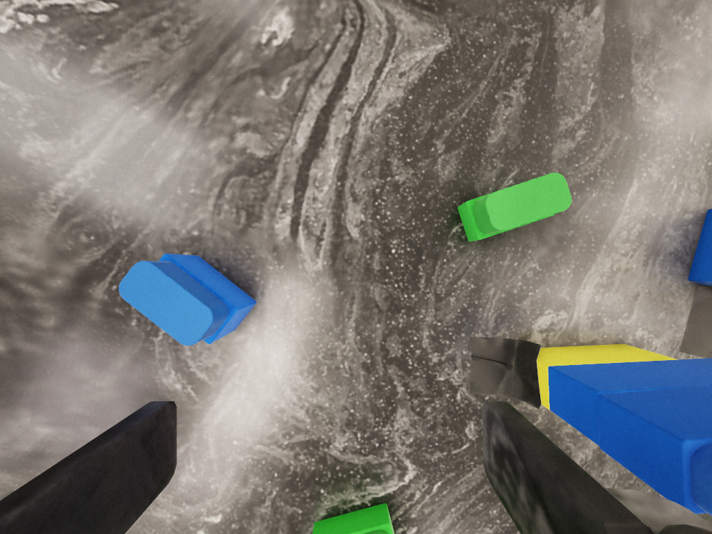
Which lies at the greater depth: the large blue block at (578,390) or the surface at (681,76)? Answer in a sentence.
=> The surface at (681,76) is the farther one.
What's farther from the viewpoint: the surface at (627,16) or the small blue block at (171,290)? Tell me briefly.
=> The surface at (627,16).
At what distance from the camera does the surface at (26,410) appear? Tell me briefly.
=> 0.217 m or so.
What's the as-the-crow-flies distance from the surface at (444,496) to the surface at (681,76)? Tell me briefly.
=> approx 0.408 m
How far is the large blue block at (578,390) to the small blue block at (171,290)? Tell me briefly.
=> About 0.255 m.
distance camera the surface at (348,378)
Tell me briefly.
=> About 0.220 m from the camera.
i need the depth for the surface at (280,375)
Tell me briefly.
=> Maybe 0.220 m.
